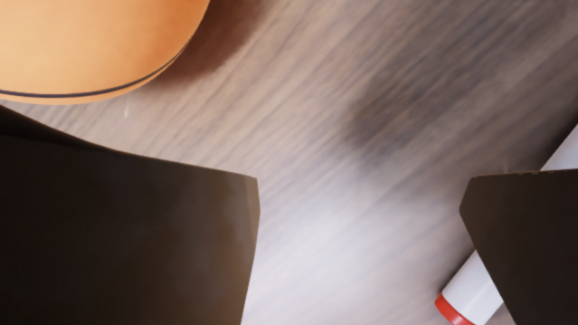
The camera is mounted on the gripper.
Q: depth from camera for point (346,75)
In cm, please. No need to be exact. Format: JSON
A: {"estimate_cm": 14}
